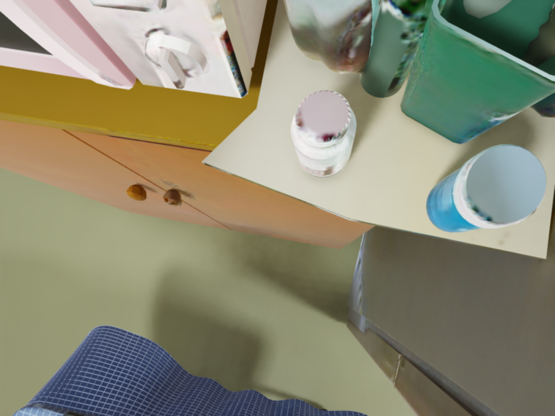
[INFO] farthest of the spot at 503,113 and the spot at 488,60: the spot at 503,113
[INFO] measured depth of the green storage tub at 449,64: 250 mm
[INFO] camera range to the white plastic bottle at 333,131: 249 mm
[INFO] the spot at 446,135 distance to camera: 340 mm
